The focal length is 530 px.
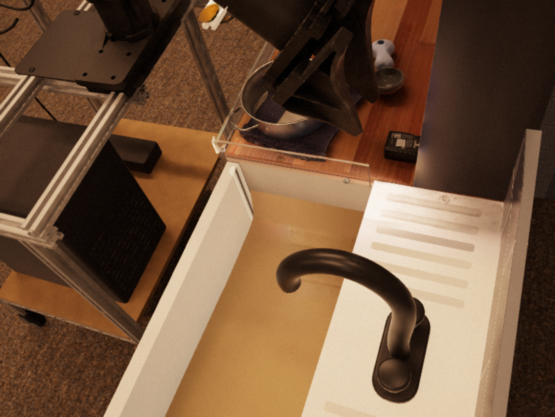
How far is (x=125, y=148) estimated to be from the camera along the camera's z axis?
3.377 feet

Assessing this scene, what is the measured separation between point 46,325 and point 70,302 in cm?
22.7

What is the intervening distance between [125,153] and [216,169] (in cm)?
25.5

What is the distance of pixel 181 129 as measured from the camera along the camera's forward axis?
3.544ft

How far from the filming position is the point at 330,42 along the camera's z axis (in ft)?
1.271

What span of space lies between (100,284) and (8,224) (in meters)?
0.258

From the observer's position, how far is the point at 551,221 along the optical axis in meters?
1.008

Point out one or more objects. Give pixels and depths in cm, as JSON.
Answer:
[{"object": "silver metal pot", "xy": [301, 127], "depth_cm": 52.3}]

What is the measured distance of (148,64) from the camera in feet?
2.146

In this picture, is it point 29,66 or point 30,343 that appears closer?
point 29,66

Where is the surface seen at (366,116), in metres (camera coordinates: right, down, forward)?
(0.092, -0.094, 0.548)

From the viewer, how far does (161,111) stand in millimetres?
1369

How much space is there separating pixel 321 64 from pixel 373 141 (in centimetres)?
13.7

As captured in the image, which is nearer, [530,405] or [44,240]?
[44,240]

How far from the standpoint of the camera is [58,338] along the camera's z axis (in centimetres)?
105.7

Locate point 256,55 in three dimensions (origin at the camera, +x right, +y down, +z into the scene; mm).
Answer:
(-55, -407, 1423)

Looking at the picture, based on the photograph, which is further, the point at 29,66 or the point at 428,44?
the point at 29,66

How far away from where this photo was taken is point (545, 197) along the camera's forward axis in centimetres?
103.3
